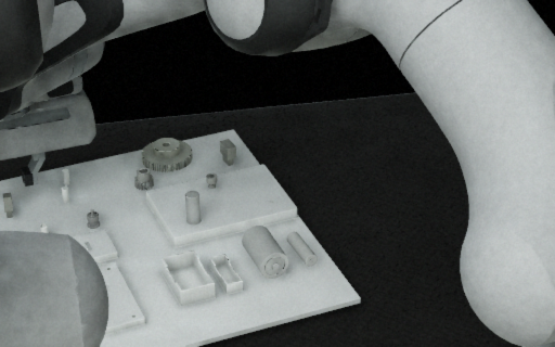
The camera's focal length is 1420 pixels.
The depth of the grey rectangular block near (228, 150) is 173 cm.
Relative to the camera, the grey peg near (194, 218) sits at a depth of 161 cm.
Of the thick grey cylinder near (267, 257) and the point at (534, 195), the camera is closer to the point at (534, 195).
The camera is separated from the point at (475, 137) by 104 cm.
By my estimate, the large grey gear near (167, 153) is 174 cm from the camera.
